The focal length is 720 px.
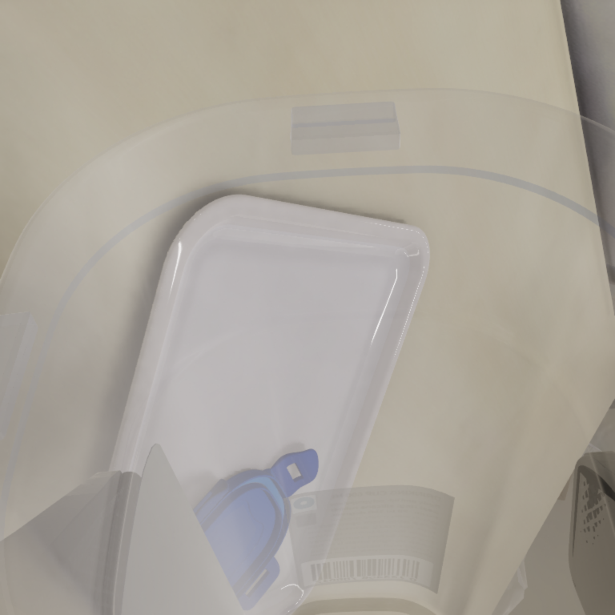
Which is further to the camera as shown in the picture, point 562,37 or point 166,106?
point 562,37

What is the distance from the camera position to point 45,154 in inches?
8.77

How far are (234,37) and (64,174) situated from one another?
0.265 feet

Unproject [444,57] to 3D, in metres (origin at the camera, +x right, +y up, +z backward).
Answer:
(0.069, 0.127, -0.363)

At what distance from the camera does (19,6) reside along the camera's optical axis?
20.0 cm

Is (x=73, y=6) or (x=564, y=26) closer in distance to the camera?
(x=73, y=6)

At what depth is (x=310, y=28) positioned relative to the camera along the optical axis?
28.6 cm

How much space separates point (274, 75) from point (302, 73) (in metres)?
0.016

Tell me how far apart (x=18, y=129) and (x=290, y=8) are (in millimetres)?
118

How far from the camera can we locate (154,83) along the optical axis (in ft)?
0.794

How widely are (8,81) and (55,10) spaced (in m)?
0.025

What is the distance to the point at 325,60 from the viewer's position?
0.300 m

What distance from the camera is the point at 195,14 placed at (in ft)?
0.800

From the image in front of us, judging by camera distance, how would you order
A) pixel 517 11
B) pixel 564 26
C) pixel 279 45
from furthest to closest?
pixel 564 26, pixel 517 11, pixel 279 45

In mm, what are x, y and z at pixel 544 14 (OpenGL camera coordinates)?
(139, 173, -422)

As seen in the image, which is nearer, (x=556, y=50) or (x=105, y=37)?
(x=105, y=37)

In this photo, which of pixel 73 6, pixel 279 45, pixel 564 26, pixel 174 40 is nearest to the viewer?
pixel 73 6

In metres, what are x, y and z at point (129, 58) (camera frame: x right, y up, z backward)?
(-0.058, 0.080, -0.232)

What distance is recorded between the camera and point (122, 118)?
0.238 m

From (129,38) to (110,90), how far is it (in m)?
0.018

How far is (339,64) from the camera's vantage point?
1.006 ft

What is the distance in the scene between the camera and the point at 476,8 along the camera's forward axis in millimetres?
368

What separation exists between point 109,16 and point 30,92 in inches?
1.36
